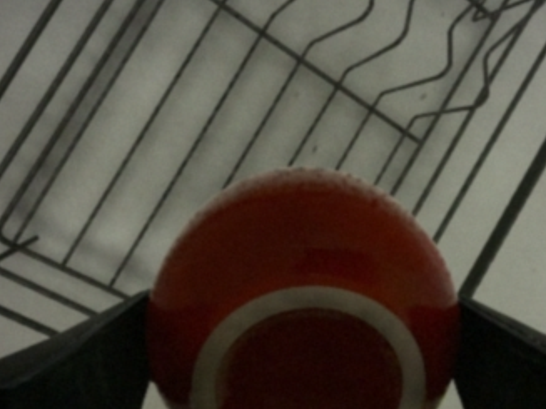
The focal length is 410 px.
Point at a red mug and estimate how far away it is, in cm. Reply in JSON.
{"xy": [283, 286], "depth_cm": 8.2}
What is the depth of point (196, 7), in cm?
27.8
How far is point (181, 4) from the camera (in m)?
0.276
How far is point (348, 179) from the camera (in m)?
0.104
